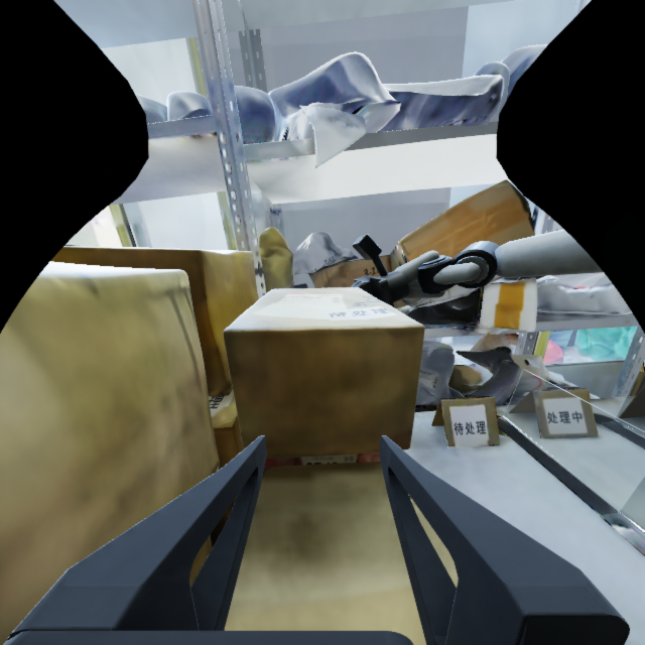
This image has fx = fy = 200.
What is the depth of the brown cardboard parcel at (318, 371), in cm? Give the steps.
Real size ≈ 13.7 cm
Edge pixels: (229, 375), (420, 367)
Size in the image = √((420 - 229)² + (375 - 367)²) = 191 px
Distance = focal length × real size / size in the image = 200 × 13.7 / 191 = 14.3 cm
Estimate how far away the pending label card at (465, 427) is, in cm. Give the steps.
Real size ≈ 9.8 cm
Edge pixels: (464, 397), (466, 447)
Size in the image = √((466 - 464)² + (447 - 397)²) = 50 px
Distance = focal length × real size / size in the image = 200 × 9.8 / 50 = 39.2 cm
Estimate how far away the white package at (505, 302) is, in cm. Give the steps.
Real size ≈ 10.5 cm
Edge pixels: (505, 282), (505, 328)
Size in the image = 328 - 282 = 46 px
Distance = focal length × real size / size in the image = 200 × 10.5 / 46 = 45.7 cm
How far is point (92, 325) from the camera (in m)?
0.072
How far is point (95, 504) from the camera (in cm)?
7.0
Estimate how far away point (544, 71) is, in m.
0.009
